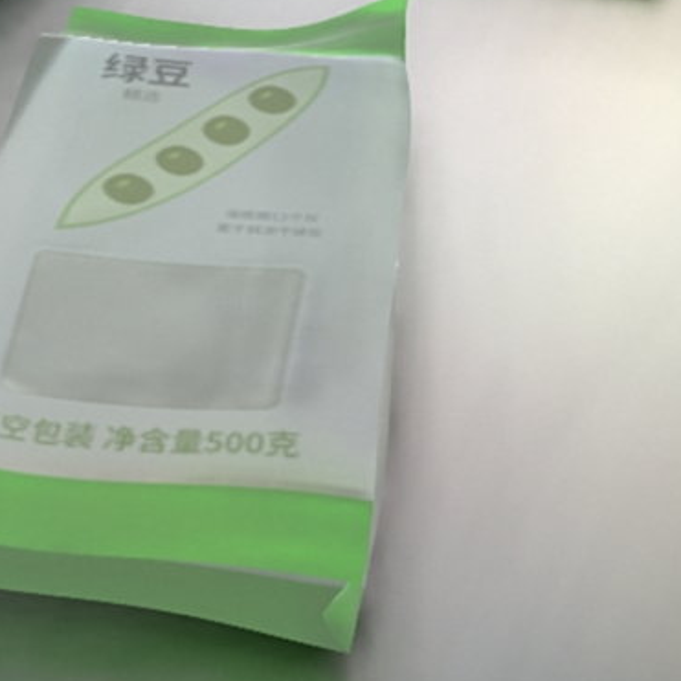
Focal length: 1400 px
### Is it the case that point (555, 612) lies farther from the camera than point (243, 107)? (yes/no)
no

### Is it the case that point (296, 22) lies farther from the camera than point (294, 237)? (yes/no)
yes

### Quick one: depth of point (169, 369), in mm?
389 mm

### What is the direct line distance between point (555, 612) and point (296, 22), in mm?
302 mm

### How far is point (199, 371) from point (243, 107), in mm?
122 mm

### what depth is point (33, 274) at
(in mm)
411 mm

